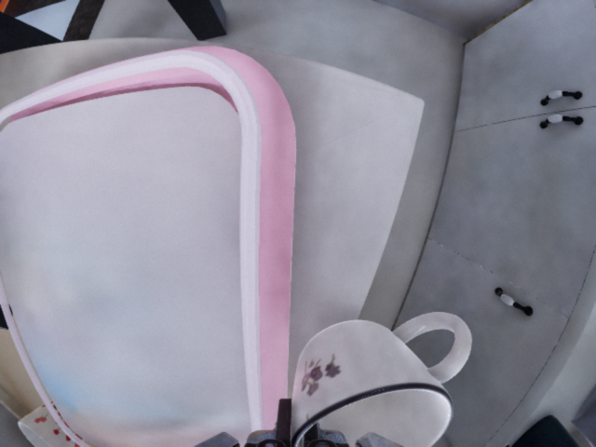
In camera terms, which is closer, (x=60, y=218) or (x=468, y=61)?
(x=60, y=218)

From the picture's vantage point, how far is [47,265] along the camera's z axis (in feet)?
0.407

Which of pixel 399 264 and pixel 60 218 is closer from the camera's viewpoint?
pixel 60 218

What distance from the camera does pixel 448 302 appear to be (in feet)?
2.300

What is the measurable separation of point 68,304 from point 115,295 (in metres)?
0.046

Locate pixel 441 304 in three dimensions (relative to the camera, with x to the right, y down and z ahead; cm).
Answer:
(44.6, 25.3, 73.0)

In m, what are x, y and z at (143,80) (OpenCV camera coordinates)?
(-0.083, -0.077, 0.115)

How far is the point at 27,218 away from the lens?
11.6cm

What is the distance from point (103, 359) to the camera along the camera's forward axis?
141mm

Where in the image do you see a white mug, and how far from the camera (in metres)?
[372,371], 0.099 metres

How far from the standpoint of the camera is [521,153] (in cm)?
50.0

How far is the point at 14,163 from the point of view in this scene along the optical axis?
10.7cm

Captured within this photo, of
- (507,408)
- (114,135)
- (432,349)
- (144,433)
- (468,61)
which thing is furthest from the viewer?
(468,61)

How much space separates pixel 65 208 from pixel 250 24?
988 millimetres

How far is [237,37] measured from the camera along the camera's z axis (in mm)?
805

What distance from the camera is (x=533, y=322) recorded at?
375 millimetres

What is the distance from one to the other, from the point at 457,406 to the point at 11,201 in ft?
2.834

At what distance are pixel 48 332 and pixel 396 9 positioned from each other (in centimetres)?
127.2
